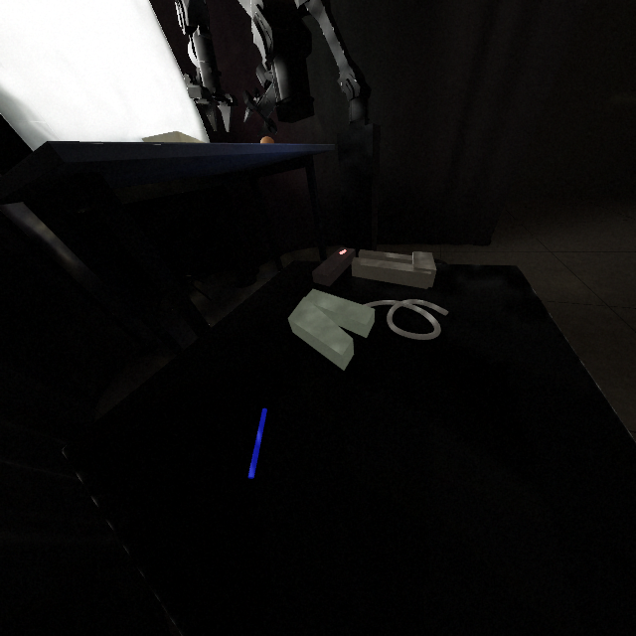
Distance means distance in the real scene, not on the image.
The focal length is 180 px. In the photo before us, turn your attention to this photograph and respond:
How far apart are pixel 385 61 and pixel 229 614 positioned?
6.670 ft

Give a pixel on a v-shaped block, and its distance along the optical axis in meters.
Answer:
[317,319], 0.316 meters

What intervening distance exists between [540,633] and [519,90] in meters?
1.843

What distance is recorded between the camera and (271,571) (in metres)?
0.142

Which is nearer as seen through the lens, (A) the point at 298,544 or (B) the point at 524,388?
(A) the point at 298,544

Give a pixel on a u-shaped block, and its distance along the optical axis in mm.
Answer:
(401, 271), 401 mm

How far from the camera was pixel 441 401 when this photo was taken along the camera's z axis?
0.215 meters

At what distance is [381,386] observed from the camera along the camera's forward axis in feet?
0.795

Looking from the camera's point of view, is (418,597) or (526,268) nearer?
(418,597)

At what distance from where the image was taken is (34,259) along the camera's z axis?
730mm

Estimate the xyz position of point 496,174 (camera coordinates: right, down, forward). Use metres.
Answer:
(1.116, -0.899, 1.154)

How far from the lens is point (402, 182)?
138.3 centimetres

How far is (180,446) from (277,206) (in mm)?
1949

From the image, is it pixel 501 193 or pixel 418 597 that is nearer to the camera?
pixel 418 597

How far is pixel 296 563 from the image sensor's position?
14.3cm

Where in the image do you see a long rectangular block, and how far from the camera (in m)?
(337, 266), 0.479 m

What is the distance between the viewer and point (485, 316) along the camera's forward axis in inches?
12.00

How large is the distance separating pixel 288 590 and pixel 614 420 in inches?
12.79

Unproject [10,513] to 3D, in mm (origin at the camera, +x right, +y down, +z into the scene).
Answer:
(-607, 386, 364)

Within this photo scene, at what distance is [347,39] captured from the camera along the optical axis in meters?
1.096
